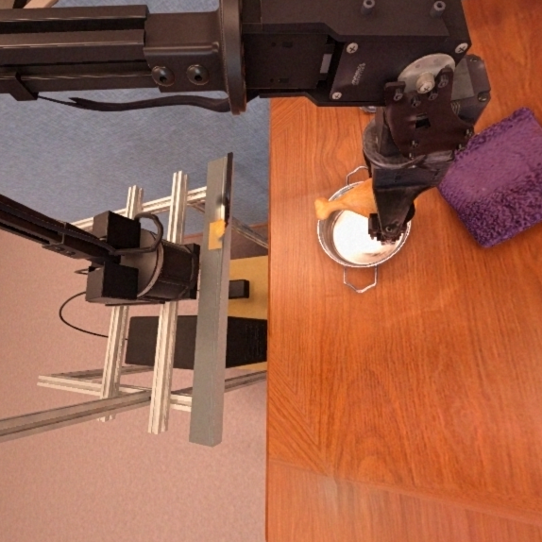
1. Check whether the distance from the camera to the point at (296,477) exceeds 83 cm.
No
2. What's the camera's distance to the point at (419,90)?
The photo places the point at (419,90) at a depth of 11.6 cm.
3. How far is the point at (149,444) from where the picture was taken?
The point at (149,444) sits 125.6 cm from the camera.
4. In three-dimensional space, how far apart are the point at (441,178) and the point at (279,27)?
Going straight from the point at (441,178) to the point at (279,27) covers 15.2 cm.
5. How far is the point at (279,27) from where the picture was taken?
The point at (279,27) sits 9.8 cm from the camera.
